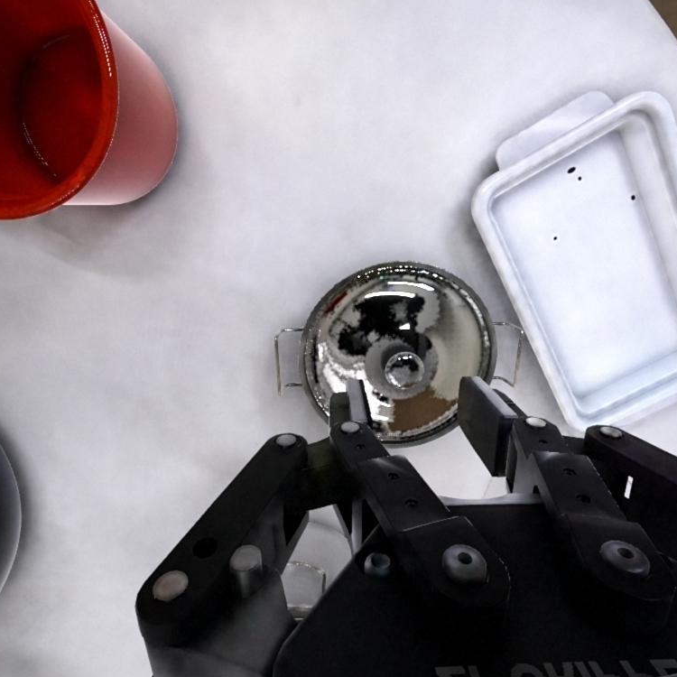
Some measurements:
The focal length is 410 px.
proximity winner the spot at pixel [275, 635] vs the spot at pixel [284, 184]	the spot at pixel [275, 635]
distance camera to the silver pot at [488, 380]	21.3 centimetres
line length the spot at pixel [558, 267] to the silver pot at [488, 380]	7.9 centimetres
